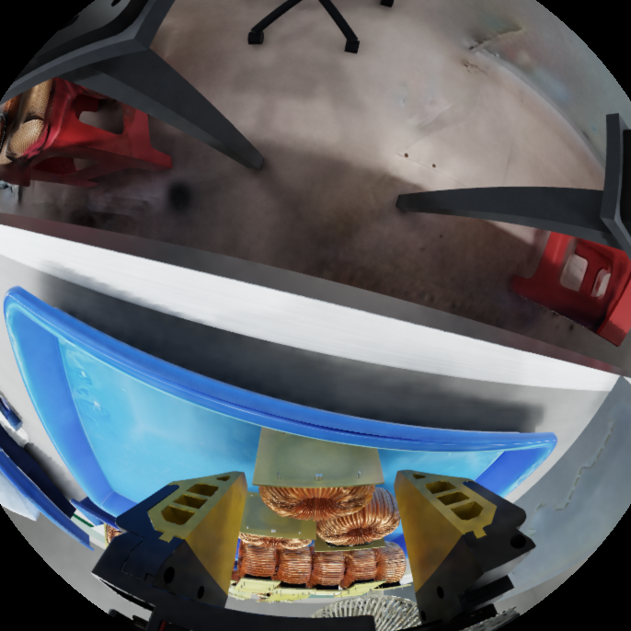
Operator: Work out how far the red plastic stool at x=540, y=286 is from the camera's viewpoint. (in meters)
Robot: 0.661
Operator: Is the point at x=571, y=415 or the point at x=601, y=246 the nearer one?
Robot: point at x=571, y=415
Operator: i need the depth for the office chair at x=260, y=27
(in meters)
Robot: 0.401
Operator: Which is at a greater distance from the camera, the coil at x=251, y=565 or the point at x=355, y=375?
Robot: coil at x=251, y=565
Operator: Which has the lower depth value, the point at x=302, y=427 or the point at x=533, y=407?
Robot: point at x=302, y=427
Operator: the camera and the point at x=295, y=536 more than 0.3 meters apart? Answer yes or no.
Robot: no
